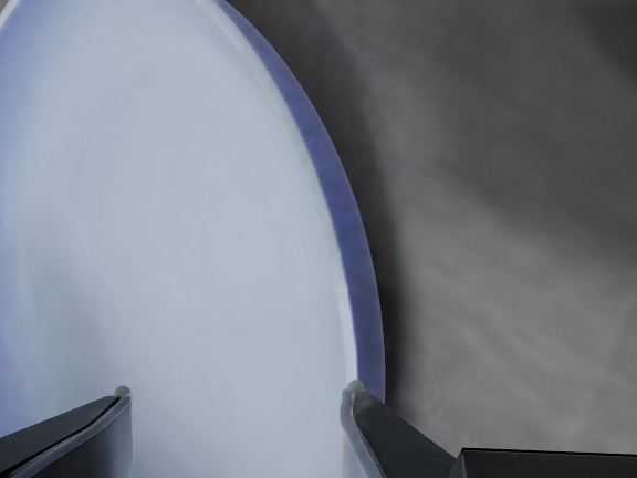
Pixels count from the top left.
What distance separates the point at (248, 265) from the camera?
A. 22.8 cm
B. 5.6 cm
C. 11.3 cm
A
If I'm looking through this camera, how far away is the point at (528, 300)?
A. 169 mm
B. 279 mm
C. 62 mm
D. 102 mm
A
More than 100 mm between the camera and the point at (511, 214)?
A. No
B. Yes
B
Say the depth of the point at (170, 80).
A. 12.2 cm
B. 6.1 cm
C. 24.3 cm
C
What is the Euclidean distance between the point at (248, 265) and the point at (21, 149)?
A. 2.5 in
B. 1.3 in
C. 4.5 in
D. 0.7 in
C
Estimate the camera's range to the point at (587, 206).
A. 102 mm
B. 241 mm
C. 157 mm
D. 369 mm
C
